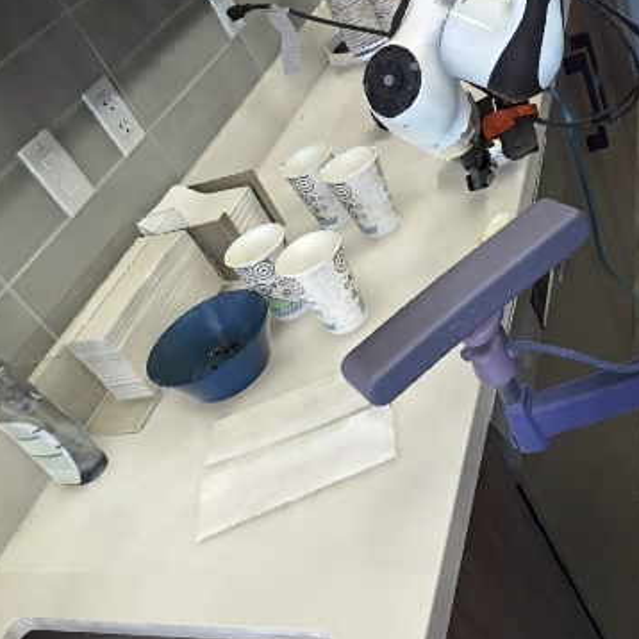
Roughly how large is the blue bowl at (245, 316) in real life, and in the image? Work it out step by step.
True span ≈ 16.6 cm
Edge pixels: (152, 381), (269, 323)
Apparent span = √((269 - 152)² + (381 - 323)²) = 131 px
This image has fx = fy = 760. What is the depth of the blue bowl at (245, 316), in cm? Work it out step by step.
Depth = focal length × true span / apparent span = 760 × 16.6 / 131 = 96.3 cm
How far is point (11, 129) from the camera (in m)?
1.036
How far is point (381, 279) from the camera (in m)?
1.041
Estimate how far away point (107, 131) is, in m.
1.189
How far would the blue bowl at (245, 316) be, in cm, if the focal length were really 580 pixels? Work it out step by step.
Depth = focal length × true span / apparent span = 580 × 16.6 / 131 = 73.5 cm
